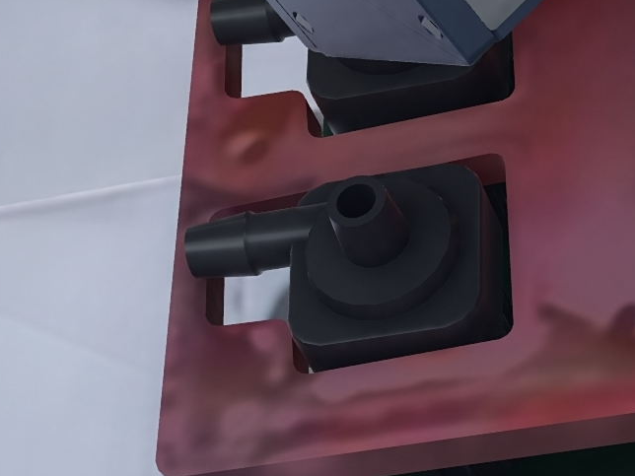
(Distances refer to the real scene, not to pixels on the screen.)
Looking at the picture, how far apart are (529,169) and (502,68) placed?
0.110ft

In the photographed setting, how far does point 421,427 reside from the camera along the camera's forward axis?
0.527 m

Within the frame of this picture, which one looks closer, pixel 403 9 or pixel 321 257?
pixel 403 9

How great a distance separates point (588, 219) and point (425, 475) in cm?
8.4

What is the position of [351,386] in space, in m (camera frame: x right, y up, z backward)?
(0.007, -0.029, -0.538)

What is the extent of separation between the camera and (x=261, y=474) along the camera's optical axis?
53.7 centimetres

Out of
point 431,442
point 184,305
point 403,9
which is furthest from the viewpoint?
point 184,305

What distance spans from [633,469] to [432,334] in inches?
2.82

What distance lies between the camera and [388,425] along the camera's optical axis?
53.0 cm

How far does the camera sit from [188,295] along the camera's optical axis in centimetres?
56.5

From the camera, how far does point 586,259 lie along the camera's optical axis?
1.761 feet

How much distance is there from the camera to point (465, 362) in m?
0.532

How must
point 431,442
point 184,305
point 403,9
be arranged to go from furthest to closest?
1. point 184,305
2. point 431,442
3. point 403,9

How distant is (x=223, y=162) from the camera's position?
0.583 meters

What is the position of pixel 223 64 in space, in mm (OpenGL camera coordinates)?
(-20, 37, -599)

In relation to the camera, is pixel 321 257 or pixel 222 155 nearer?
pixel 321 257

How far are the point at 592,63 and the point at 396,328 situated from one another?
0.073 m

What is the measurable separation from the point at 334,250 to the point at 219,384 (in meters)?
0.035

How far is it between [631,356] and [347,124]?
9.3 cm

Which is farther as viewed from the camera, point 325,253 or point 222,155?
point 222,155

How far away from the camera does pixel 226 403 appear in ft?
1.791

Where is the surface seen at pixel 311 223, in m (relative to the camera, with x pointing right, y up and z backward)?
(-0.001, 0.003, -0.554)

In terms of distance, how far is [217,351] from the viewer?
55.4 cm
